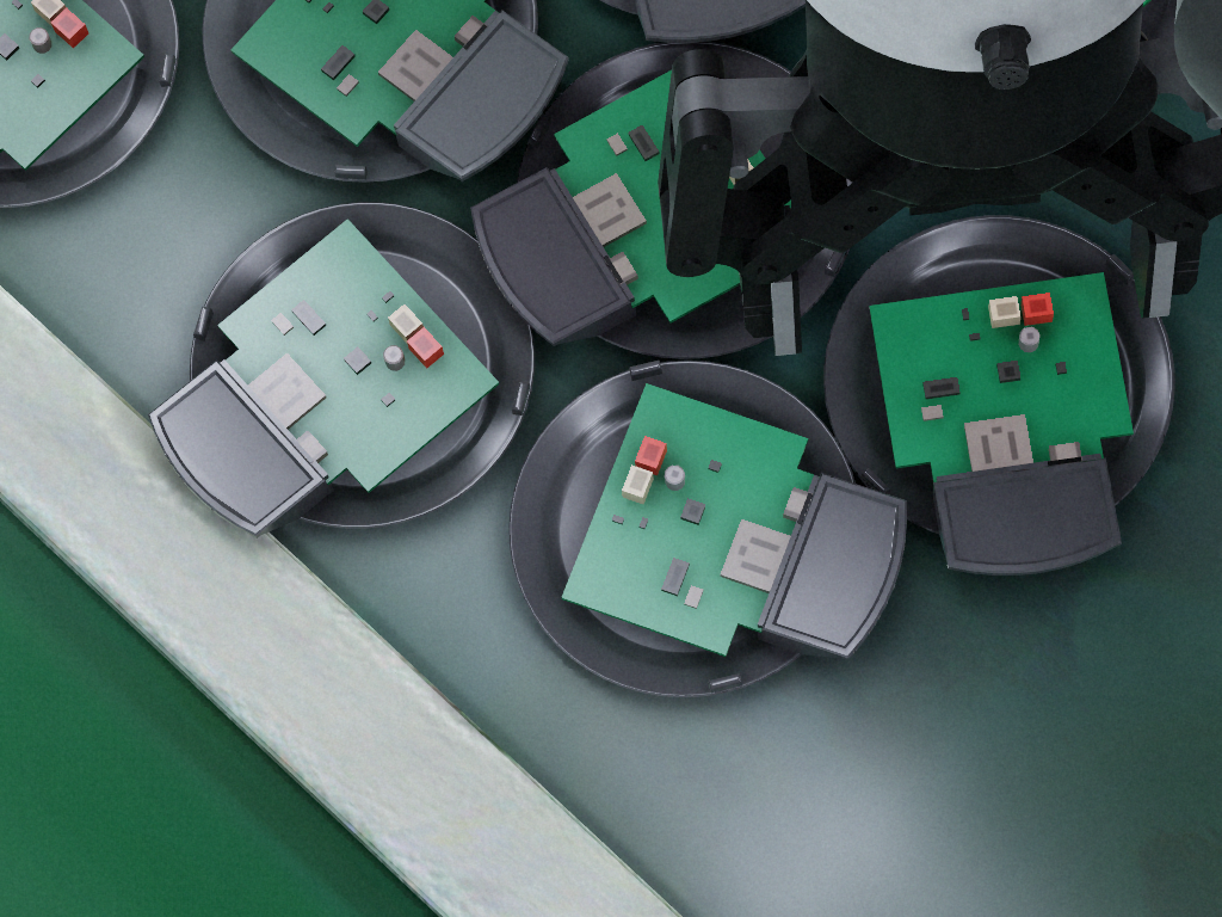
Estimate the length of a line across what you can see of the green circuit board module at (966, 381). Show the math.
Physical span ≈ 8.9 cm
Edges: (833, 326), (1154, 459)
Span in pixels = √((1154 − 833)² + (459 − 326)²) = 347 px
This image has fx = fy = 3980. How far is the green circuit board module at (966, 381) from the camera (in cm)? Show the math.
Distance from the camera = focal length × physical span / span in pixels = 3980 × 8.9 / 347 = 102.1 cm
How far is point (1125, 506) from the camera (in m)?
1.010
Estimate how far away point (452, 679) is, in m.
1.004
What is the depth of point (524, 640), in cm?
100.6
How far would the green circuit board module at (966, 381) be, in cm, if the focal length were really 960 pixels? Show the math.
Distance from the camera = focal length × physical span / span in pixels = 960 × 8.9 / 347 = 24.6 cm
